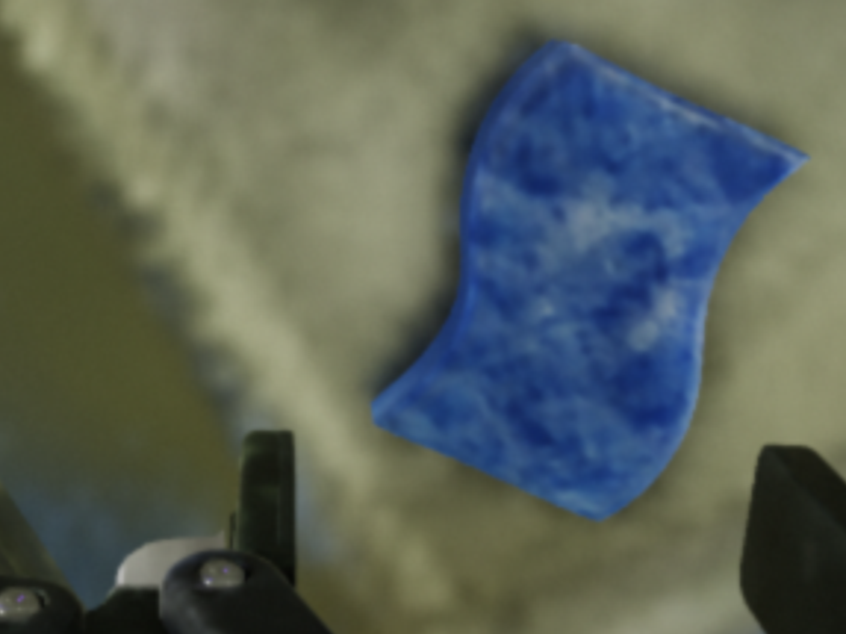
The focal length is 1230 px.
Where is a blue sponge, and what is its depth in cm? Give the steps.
Pixel: (514, 364)
Endpoints: (494, 477), (667, 91)
Apparent size = sqrt((667 - 494)^2 + (477 - 91)^2) = 423 px
Physical size: about 10.9 cm
Depth = focal length * physical size / apparent size = 1230 * 10.9 / 423 = 31.7 cm
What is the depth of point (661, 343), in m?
0.32
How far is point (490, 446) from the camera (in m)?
0.33
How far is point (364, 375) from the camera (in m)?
0.34
